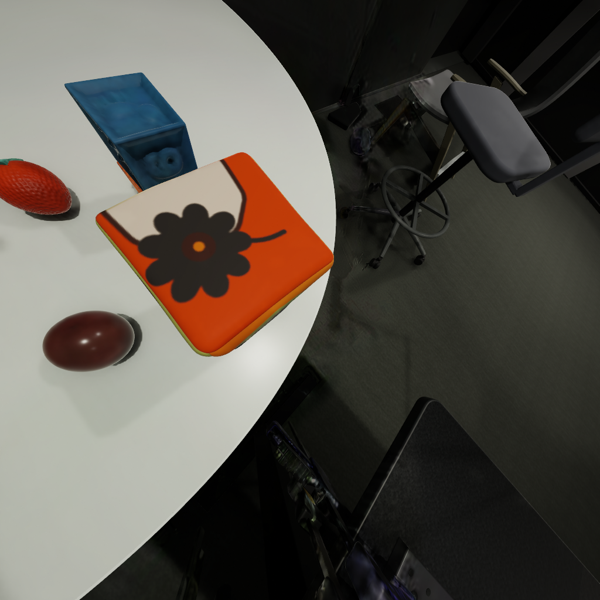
Does the camera see the small red fruit at column 22, row 190 from a shorter distance than point column 57, row 152? (yes/no) Answer: Yes
Distance of the picture block at column 197, row 222 from the lens in centimeters? Answer: 7.7 centimeters
Please tell me the depth of the swivel chair at column 491, row 133 as seen from the camera. Use centimeters. Answer: 67.9 centimeters
The dark red fruit at column 89, row 351 from the small red fruit at column 22, row 190, distance in centimeters? Answer: 16.6 centimeters
Along the camera's viewing axis, how much farther is point column 88, row 64 than the dark red fruit at column 89, row 351 in centimeters? Answer: 10.5 centimeters
Now determine: point column 125, row 89 or point column 244, row 171, which is farther from the camera? Answer: Point column 125, row 89
how far between the blue block at column 116, row 99 and the picture block at column 197, row 222
Use centimeters. Answer: 16.3 centimeters
From point column 125, row 89, how far is point column 391, row 516 in centimeters? Answer: 46.2 centimeters
